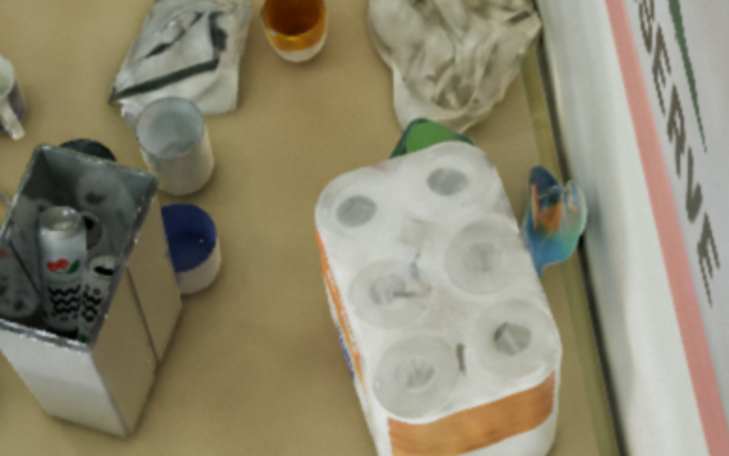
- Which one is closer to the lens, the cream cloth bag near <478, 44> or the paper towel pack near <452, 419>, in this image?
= paper towel pack
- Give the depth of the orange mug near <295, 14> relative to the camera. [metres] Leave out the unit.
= 2.88
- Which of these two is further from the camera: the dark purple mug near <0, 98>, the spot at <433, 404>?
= dark purple mug near <0, 98>
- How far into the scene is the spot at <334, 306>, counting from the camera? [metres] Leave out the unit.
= 2.58
